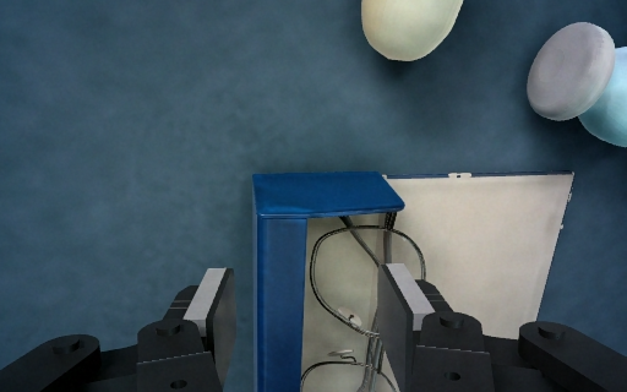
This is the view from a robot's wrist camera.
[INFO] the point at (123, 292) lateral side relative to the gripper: left
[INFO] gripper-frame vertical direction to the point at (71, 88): up
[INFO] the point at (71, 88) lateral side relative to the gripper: left
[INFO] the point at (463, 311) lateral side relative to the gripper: right
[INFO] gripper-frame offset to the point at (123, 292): left by 76 mm, down by 26 mm and forward by 77 mm
